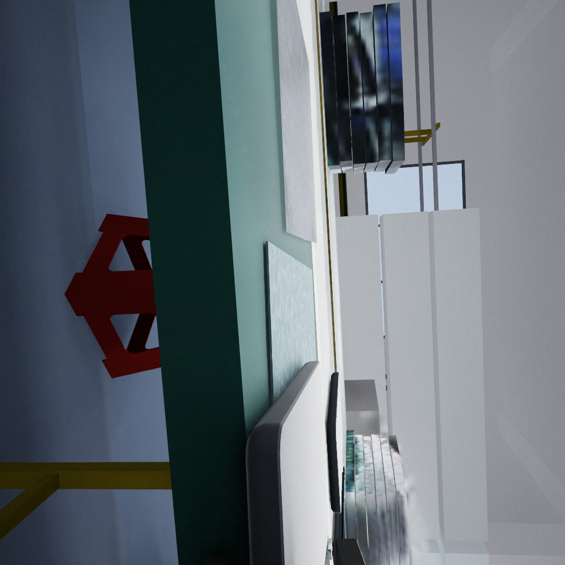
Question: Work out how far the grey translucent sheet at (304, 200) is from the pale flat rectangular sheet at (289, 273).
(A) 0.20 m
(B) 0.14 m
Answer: (B)

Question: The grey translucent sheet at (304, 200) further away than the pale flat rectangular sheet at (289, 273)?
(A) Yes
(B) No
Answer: (A)

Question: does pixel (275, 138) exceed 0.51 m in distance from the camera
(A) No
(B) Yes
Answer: (A)

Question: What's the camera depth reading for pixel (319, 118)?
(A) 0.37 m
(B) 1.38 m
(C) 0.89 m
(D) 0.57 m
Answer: (C)

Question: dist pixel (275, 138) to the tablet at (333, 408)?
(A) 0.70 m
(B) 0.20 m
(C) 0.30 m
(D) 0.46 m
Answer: (D)

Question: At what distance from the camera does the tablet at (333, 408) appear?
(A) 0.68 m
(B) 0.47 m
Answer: (A)

